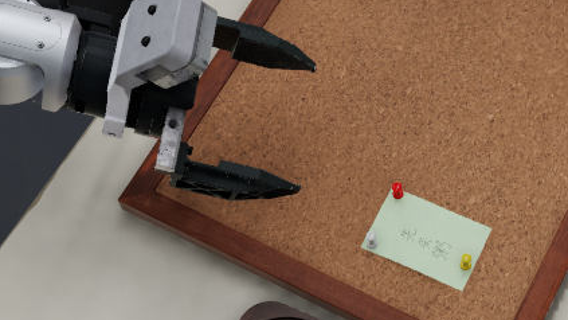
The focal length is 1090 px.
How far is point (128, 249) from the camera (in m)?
0.757
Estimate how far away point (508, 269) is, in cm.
74.4
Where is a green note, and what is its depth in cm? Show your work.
Pixel: (410, 218)
Endpoints: (376, 216), (476, 259)
Apparent size = sqrt((476 - 376)^2 + (259 - 216)^2) = 109 px
Physical size: about 7.5 cm
Depth = focal length * physical size / apparent size = 1090 * 7.5 / 109 = 75.0 cm
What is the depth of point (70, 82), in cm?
63.0
